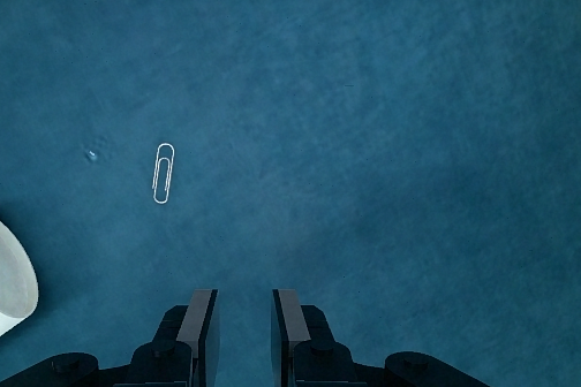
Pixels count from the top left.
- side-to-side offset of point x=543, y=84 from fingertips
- right 13.7 centimeters
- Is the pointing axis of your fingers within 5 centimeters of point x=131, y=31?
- no
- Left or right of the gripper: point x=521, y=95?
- right
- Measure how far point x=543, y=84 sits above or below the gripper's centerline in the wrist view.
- up 7.0 centimeters
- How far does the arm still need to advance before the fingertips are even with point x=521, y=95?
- 11.1 centimeters
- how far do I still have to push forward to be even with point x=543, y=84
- 11.1 centimeters
